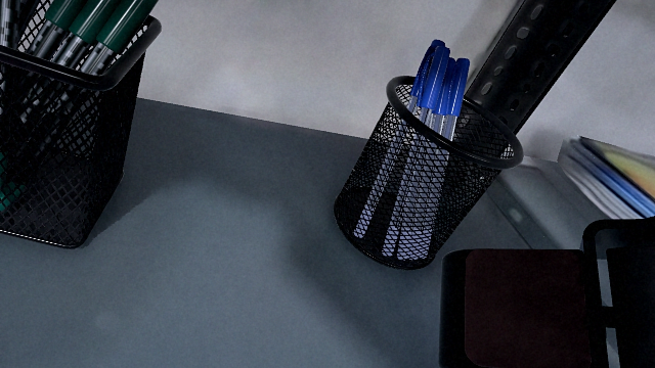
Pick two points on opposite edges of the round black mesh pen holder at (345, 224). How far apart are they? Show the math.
Actual size ~ 13.0 cm
Edge pixels: (389, 267), (466, 96)
Apparent size = sqrt((466 - 389)**2 + (267 - 96)**2) = 188 px
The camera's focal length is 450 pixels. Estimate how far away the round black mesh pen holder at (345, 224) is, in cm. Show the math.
Distance from the camera = focal length * actual size / apparent size = 450 * 13.0 / 188 = 31.1 cm
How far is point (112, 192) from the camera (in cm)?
25.1
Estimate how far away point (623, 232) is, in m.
0.085
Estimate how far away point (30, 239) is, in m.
0.211
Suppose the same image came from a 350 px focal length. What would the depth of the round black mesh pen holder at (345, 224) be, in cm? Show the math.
Distance from the camera = focal length * actual size / apparent size = 350 * 13.0 / 188 = 24.2 cm
